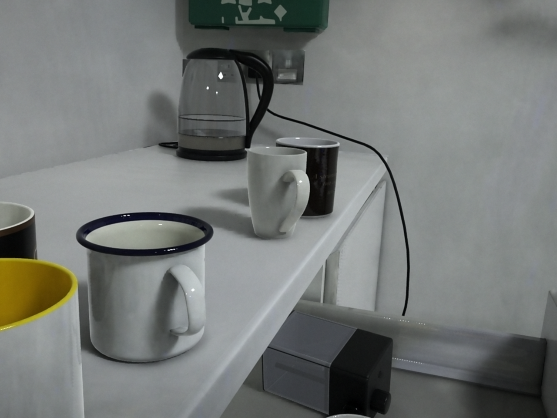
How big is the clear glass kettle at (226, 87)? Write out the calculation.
Physical size ≈ 22.1 cm
Edges: (221, 150), (230, 48)
Size in pixels = √((230 - 221)² + (150 - 48)²) = 102 px
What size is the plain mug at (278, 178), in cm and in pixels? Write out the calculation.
Physical size ≈ 11.7 cm
Edges: (278, 146), (278, 239)
Size in pixels = 239 - 146 = 93 px
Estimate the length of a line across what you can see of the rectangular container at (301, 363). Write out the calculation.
Physical size ≈ 10.9 cm
Edges: (290, 400), (317, 317)
Size in pixels = √((317 - 290)² + (400 - 317)²) = 87 px
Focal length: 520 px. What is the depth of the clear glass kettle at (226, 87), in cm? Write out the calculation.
Depth = focal length · physical size / size in pixels = 520 · 22.1 / 102 = 112.7 cm
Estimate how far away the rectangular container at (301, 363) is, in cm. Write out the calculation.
Depth = focal length · physical size / size in pixels = 520 · 10.9 / 87 = 65.1 cm
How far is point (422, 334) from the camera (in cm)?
71.8
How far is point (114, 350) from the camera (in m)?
0.342
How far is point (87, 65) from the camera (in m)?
1.048
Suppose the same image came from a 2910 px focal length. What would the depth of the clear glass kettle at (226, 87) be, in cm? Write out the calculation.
Depth = focal length · physical size / size in pixels = 2910 · 22.1 / 102 = 630.5 cm
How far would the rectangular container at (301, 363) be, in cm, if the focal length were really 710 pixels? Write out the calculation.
Depth = focal length · physical size / size in pixels = 710 · 10.9 / 87 = 89.0 cm
